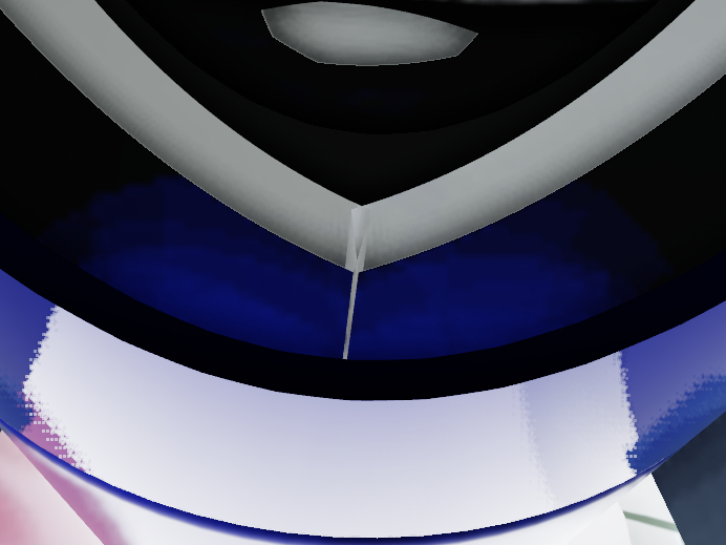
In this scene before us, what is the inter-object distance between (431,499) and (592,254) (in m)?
0.011

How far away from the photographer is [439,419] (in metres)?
0.019

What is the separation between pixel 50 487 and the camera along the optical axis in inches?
5.85

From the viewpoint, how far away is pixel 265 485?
0.024 metres

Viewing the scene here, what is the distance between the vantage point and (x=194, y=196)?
1.8 cm

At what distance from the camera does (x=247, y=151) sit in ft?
0.058

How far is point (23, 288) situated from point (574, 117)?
0.015m

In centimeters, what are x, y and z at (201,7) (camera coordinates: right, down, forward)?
(-0.4, -0.7, 1.7)

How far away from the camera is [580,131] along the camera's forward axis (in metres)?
0.017

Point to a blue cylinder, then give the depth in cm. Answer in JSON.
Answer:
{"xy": [360, 444], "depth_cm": 2.0}

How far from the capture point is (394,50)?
19mm

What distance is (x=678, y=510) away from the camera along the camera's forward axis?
2.23 inches

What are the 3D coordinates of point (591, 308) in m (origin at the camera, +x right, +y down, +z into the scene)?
(0.008, 0.001, 0.023)
